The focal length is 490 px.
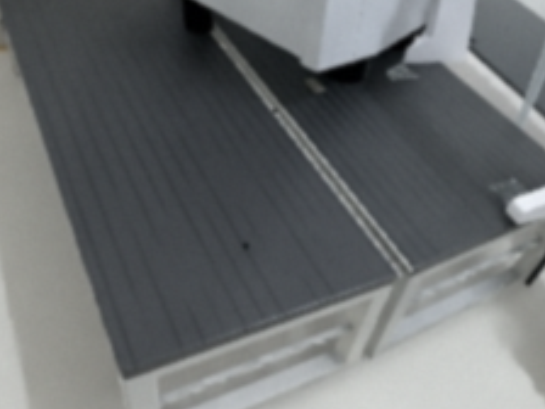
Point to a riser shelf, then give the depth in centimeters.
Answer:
(120,127), 44.1 centimeters

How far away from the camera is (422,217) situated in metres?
0.392

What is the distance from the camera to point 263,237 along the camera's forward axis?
1.197 ft

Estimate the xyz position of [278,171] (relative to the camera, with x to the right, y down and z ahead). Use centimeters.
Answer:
(1.4, -2.6, 42.0)

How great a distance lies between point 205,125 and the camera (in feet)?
1.497

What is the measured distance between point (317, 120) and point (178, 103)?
0.128 metres

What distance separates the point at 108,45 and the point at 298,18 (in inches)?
8.19

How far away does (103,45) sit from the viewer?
0.535 metres

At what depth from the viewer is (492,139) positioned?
48.0 cm

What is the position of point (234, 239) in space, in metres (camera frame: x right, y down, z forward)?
(-0.019, 0.027, 0.361)

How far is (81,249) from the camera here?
345 millimetres

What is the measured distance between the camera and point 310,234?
0.370m

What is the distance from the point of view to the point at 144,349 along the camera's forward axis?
296 mm
